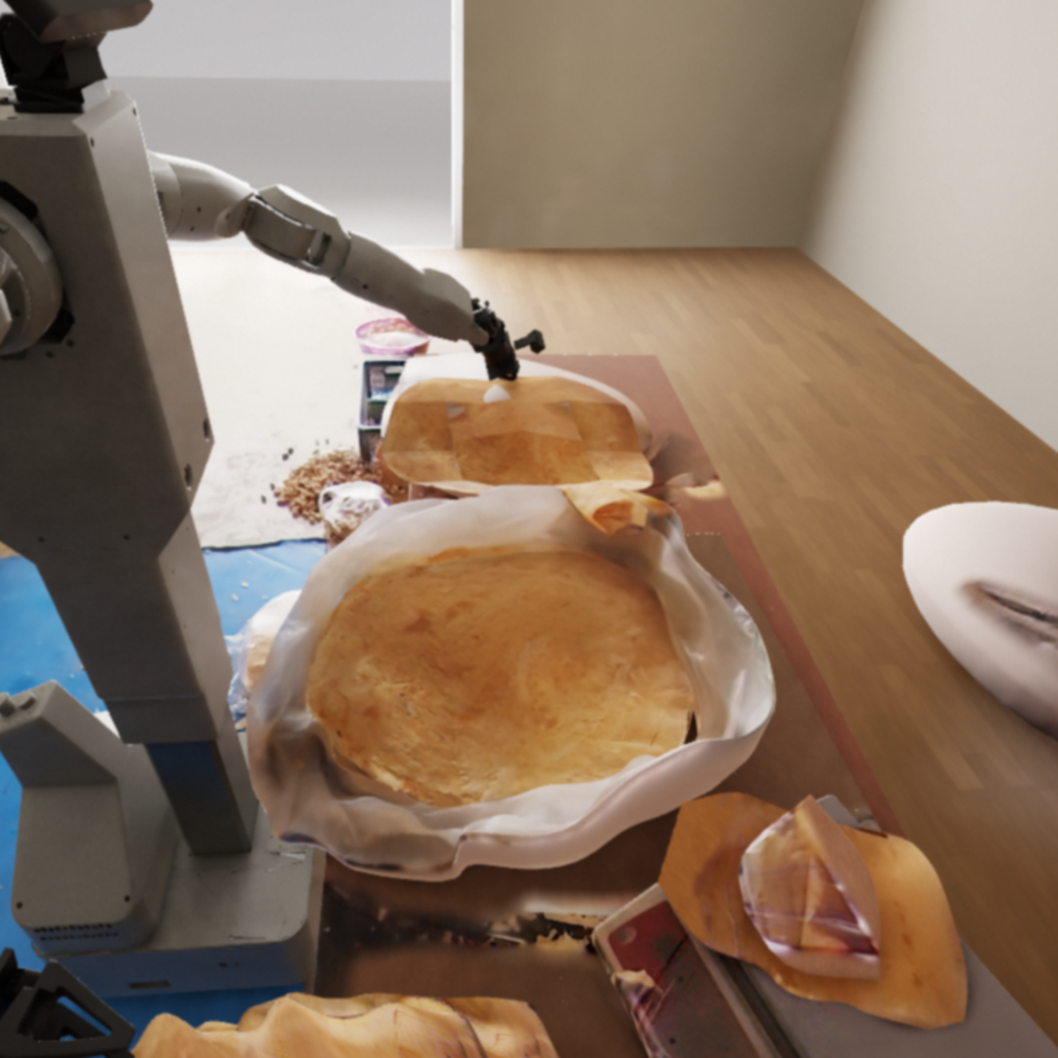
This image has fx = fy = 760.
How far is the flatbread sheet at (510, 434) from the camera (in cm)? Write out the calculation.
Actual span ≈ 56.0 cm
Edge pixels: (383, 438), (637, 432)
Apparent span = √((637 - 383)² + (438 - 432)²) = 254 px
Distance from the camera = focal length × actual span / apparent span = 760 × 56.0 / 254 = 167.6 cm
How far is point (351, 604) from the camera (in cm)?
124.2
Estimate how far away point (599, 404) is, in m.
1.715
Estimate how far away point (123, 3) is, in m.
0.707
